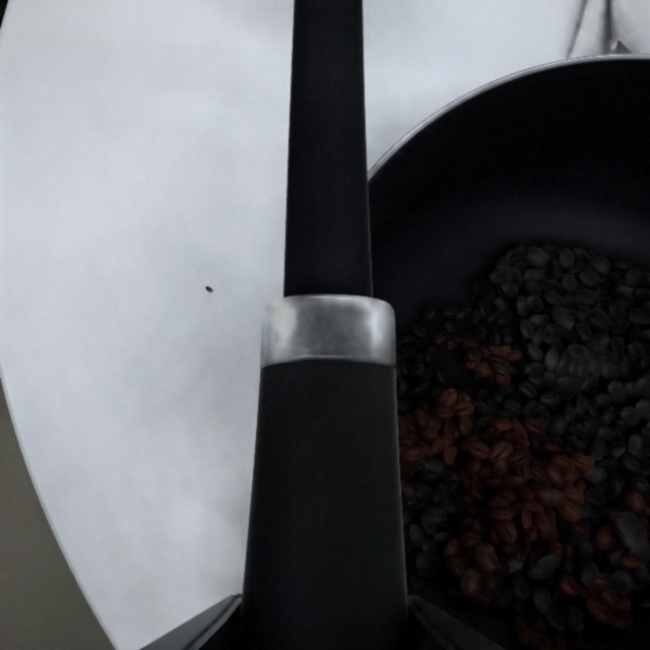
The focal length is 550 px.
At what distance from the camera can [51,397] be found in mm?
273

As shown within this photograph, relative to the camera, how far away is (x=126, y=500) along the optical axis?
0.865 ft

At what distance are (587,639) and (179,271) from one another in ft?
0.853

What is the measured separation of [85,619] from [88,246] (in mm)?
878

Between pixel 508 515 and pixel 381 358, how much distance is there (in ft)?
0.619

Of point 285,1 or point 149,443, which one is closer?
point 149,443

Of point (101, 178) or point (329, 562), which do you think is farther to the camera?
point (101, 178)

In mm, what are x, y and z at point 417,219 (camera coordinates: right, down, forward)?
(46, -52, 272)

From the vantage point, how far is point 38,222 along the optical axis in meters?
0.290

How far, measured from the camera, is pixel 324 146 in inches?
3.82

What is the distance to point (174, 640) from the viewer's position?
0.209 ft

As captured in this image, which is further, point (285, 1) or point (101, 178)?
point (285, 1)

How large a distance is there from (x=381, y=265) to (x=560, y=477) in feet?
0.422

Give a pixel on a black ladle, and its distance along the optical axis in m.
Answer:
(317, 522), 0.081 m

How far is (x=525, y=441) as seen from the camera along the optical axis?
258mm

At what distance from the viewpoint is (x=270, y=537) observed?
0.081 meters

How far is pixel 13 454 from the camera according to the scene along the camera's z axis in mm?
978

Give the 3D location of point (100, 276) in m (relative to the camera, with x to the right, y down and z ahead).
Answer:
(-0.116, -0.025, 0.285)
